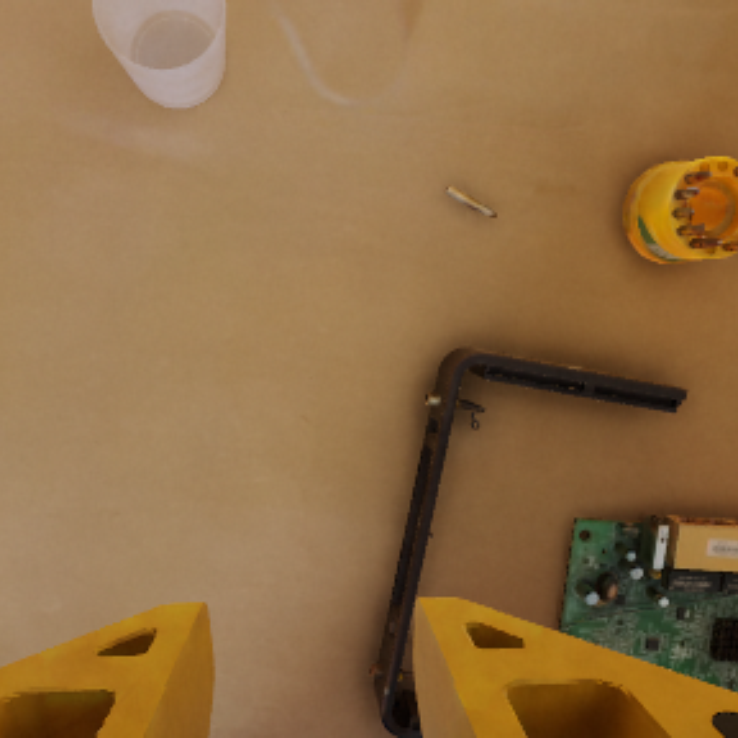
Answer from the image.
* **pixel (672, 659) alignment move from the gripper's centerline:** Right by 174 mm, down by 227 mm.
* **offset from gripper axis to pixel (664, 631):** Right by 170 mm, down by 213 mm.
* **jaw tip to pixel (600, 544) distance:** 304 mm.
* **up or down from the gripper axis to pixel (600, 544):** Down.
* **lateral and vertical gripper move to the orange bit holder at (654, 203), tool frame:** Right by 146 mm, down by 20 mm.
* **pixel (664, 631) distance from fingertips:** 337 mm.
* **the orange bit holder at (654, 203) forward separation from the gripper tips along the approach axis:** 250 mm.
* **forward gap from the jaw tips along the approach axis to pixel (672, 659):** 193 mm.
